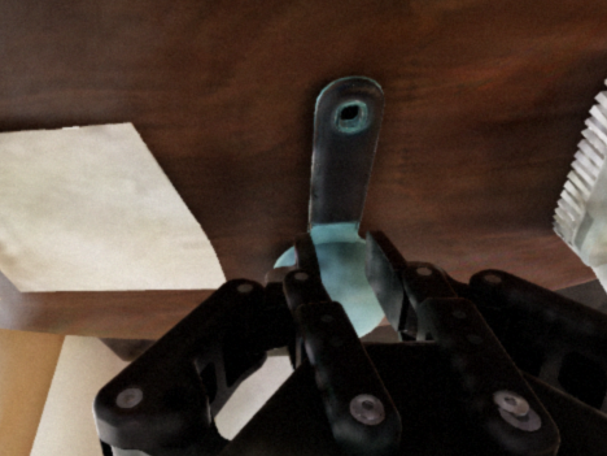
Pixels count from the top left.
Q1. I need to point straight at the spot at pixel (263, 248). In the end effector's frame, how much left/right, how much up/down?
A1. 3.2 centimetres to the left; 1.2 centimetres down

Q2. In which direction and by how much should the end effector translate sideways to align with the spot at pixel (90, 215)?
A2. 11.1 centimetres to the left

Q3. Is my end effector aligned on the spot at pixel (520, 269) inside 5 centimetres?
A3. nope

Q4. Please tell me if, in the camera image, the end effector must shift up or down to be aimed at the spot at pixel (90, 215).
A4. up

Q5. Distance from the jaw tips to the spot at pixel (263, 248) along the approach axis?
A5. about 2.9 centimetres

